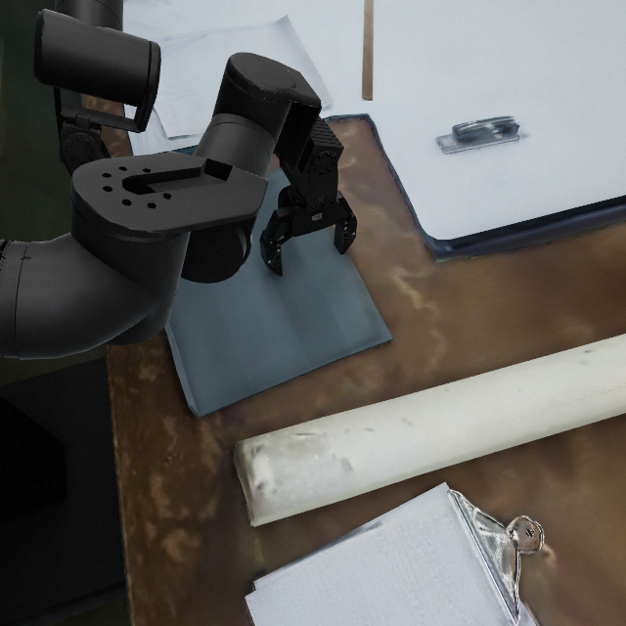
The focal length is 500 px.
Which is closest to the camera between the grey metal stapler seen at (470, 132) and the silver clip seen at (478, 528)?
Answer:
The silver clip
Distance of the grey metal stapler seen at (470, 132) relative to the silver clip seen at (478, 528)?
Answer:
68.7 centimeters
Estimate the distance from the camera to the long white roll seen at (328, 471).
Answer:
54.7 centimeters
What is the depth value of the spot at pixel (349, 65)?
Answer:
109.9 centimeters
Which is farther from the spot the photo was taken from, the long wooden ruler seen at (367, 20) or the spot at pixel (287, 456)?
Answer:
The long wooden ruler seen at (367, 20)
distance camera the spot at pixel (49, 137)
Answer:
221.9 centimeters
Between the spot at pixel (15, 187) and the spot at pixel (479, 10), what's closest to the camera?
Answer:
The spot at pixel (479, 10)
Depth of the spot at pixel (566, 14) from the viewer?
Answer:
120.7 centimeters
